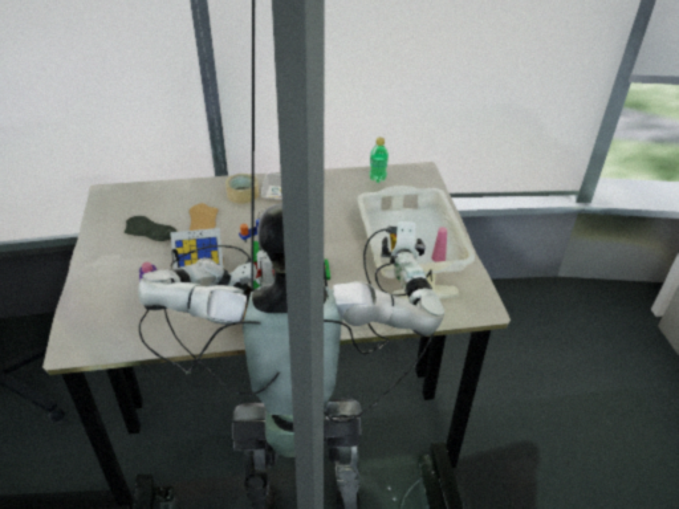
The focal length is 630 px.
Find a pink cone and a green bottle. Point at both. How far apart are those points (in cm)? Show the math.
Pink cone: at (442, 249), depth ≈ 177.1 cm
Green bottle: at (375, 161), depth ≈ 211.8 cm
Gap across the image ≈ 34.2 cm
Depth gap = 211.8 - 177.1 = 34.7 cm
Straight-line distance = sqrt(gap across the image^2 + depth gap^2) = sqrt(34.2^2 + 34.7^2) = 48.7 cm
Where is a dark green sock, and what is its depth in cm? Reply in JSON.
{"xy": [161, 232], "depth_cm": 194.5}
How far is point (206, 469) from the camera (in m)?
2.202
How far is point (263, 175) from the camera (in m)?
2.206
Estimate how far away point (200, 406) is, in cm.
240.2
